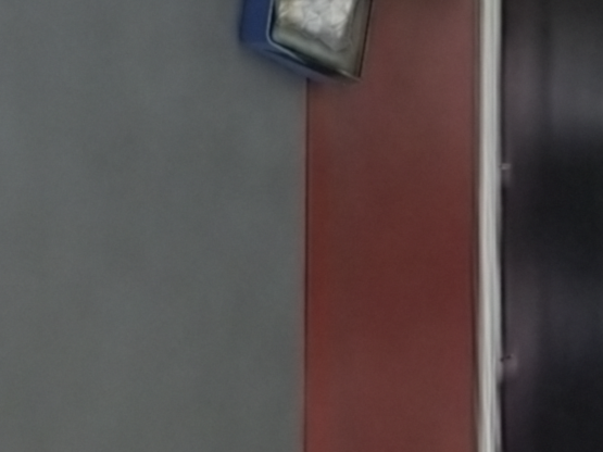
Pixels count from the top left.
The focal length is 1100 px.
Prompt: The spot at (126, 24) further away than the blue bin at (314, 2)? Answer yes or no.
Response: no

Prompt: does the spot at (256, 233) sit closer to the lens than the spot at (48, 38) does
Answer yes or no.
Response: no

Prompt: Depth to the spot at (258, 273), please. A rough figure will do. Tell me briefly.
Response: The spot at (258, 273) is at a depth of 2.1 m.

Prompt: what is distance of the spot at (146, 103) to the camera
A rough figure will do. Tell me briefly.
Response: Measured from the camera, the spot at (146, 103) is 1.8 m away.

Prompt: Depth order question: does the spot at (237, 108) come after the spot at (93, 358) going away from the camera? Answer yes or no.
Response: yes

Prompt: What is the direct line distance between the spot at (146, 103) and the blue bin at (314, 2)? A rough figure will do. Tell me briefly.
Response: Straight-line distance, the spot at (146, 103) to the blue bin at (314, 2): 0.4 m.

